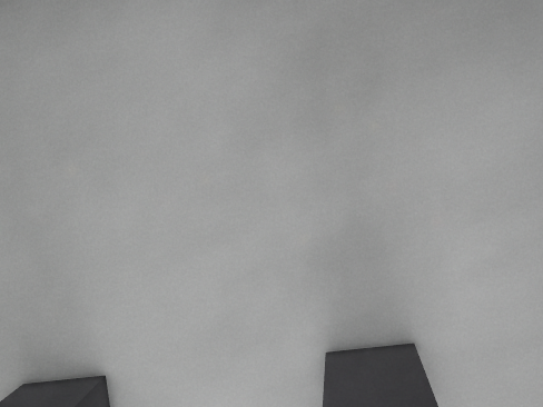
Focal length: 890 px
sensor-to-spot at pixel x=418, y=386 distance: 1.2 m
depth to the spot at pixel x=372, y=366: 1.3 m
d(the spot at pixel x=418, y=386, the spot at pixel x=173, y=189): 0.5 m
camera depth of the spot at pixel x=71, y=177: 1.4 m
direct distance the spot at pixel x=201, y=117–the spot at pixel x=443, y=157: 0.4 m
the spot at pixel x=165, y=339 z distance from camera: 1.4 m
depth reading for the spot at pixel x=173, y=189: 1.4 m
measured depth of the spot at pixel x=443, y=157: 1.4 m
